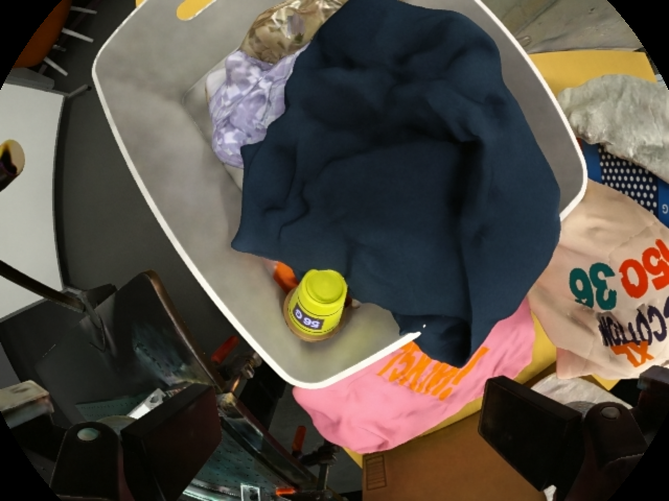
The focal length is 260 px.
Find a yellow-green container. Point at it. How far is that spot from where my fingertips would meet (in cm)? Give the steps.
Where the fingertips would meet: pixel (352, 403), depth ≈ 7.7 cm
Yellow-green container: pixel (313, 313), depth ≈ 18.1 cm
Ahead = object depth - fingertip depth = 18.1 - 7.7 = 10.4 cm
Right of the fingertips ≈ -2.2 cm
Down from the fingertips ≈ -0.7 cm
Total distance = sqrt(ahead^2 + right^2 + down^2) = sqrt(10.4^2 + (-2.2)^2 + (-0.7)^2) = 10.7 cm
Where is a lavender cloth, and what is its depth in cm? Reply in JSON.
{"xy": [246, 80], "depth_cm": 18.5}
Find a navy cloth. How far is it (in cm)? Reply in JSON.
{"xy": [393, 168], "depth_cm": 13.0}
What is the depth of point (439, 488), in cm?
25.4
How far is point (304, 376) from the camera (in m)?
0.176
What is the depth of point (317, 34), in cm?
13.9
